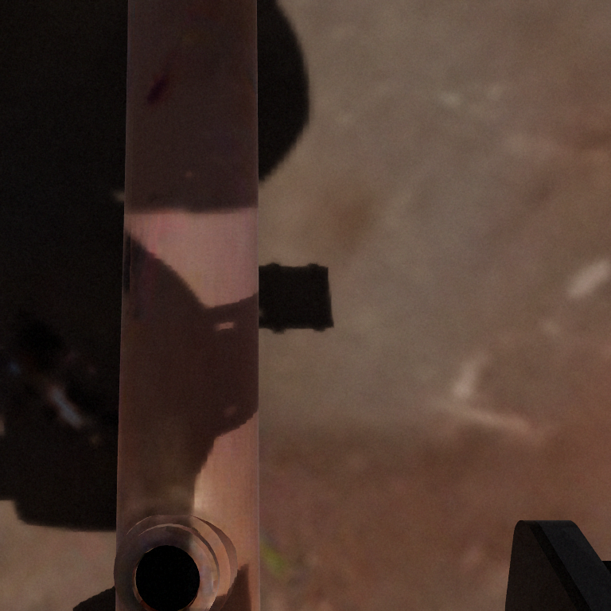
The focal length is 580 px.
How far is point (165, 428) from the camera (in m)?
0.16
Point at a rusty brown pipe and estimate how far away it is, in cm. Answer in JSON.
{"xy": [208, 208], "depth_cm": 17.1}
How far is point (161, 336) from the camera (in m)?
0.17
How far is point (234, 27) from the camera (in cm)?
18.2
